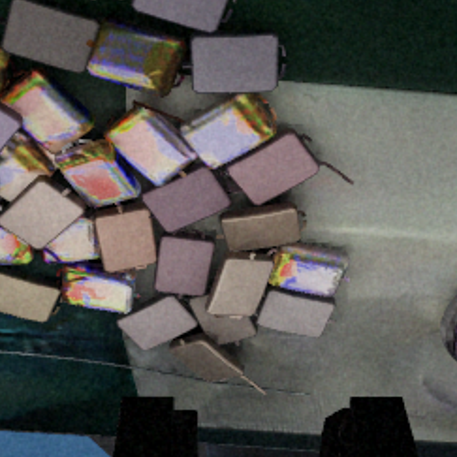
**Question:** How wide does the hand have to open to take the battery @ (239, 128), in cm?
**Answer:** Something like 2.3 centimeters.

